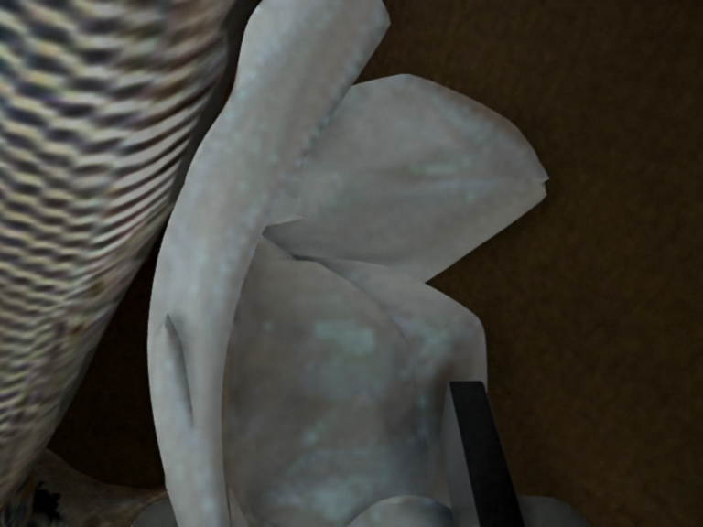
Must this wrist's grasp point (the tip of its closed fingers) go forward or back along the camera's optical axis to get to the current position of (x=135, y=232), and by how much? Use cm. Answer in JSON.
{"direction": "forward", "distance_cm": 4.9}

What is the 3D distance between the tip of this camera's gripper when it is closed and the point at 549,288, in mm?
60

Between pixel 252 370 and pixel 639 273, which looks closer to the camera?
pixel 252 370

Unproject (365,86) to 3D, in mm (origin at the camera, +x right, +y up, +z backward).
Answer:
(2, 29, -91)

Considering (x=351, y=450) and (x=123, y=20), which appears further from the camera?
(x=123, y=20)

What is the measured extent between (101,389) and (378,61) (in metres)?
0.372

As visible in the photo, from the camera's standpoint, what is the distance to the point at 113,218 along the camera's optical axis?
0.520 ft

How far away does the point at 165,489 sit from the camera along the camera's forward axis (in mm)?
328

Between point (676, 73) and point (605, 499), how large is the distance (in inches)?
4.17

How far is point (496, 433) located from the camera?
0.104m

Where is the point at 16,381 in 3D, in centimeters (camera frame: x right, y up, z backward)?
(-11.5, -4.0, -18.9)

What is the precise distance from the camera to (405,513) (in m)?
0.099

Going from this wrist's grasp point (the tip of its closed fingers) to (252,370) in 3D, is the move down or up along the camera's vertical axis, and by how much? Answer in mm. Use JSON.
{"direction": "up", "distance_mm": 18}

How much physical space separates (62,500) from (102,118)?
245 millimetres

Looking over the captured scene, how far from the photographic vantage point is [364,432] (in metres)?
0.104

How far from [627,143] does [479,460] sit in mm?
75

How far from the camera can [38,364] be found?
7.50 inches

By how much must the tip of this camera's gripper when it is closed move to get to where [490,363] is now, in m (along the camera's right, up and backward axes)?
(0.041, 0.002, -0.045)

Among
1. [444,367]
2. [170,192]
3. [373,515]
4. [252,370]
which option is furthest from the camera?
[170,192]

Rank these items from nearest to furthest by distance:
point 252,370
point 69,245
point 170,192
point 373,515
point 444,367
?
1. point 252,370
2. point 373,515
3. point 444,367
4. point 69,245
5. point 170,192

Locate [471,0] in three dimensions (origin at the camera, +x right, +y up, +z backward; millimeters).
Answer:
(32, 69, -144)

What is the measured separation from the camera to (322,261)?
99 millimetres

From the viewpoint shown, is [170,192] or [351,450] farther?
[170,192]

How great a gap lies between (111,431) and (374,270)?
14.89 inches

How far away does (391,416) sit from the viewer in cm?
10.9

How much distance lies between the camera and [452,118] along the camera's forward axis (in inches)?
3.54
